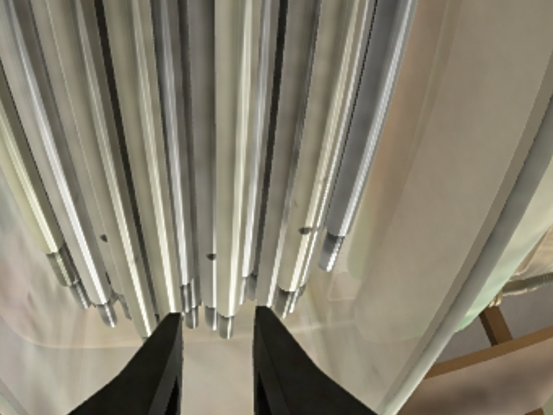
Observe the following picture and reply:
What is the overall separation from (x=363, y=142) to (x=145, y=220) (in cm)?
5.5

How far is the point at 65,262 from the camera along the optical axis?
0.460 feet

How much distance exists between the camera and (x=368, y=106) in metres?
0.109

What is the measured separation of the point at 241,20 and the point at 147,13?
1.6 cm

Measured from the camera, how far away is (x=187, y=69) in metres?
0.102

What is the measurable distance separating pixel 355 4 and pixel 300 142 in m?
0.039

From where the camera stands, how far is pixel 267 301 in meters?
0.170

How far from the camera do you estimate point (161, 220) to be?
117 millimetres

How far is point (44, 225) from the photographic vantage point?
12.2 centimetres

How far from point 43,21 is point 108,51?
1.4 centimetres

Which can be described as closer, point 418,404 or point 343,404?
point 343,404

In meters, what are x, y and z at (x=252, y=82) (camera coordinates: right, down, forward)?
(-0.004, -0.023, 0.091)

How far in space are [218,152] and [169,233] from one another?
1.18 inches

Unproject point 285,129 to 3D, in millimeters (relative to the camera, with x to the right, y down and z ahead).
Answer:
(2, -17, 110)

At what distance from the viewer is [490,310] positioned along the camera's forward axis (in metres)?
1.089

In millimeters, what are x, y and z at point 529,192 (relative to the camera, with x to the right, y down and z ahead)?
(43, -2, 77)

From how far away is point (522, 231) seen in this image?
0.154m

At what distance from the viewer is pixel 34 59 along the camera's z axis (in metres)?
0.085

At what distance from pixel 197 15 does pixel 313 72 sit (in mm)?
25
